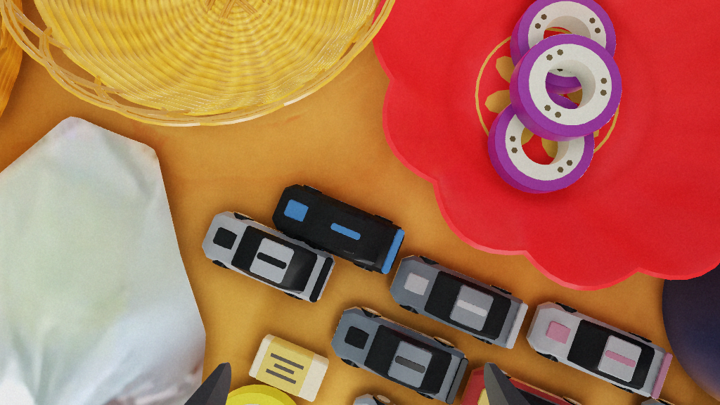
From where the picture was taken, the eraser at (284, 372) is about 21.5 cm away.
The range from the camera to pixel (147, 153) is 22.0 cm.
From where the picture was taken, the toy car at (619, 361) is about 20.6 cm away.
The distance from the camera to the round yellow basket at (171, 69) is 23.2 cm.
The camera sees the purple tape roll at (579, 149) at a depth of 21.9 cm.
